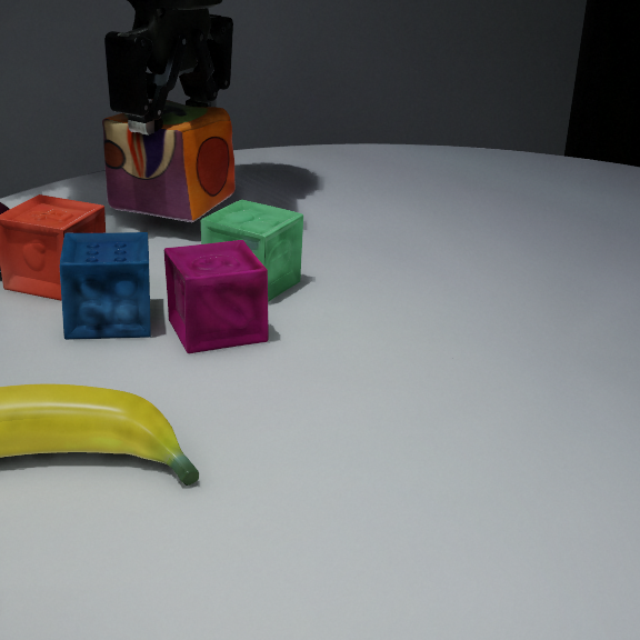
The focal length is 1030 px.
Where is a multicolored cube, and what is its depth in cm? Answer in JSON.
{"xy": [187, 177], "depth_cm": 79.8}
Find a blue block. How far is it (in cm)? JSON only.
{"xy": [106, 276], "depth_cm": 64.5}
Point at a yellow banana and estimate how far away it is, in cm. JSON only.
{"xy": [68, 420], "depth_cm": 52.1}
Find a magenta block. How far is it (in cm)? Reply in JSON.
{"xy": [232, 293], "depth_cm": 64.9}
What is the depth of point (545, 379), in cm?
65.8
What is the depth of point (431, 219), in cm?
91.9
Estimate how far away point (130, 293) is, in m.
0.652
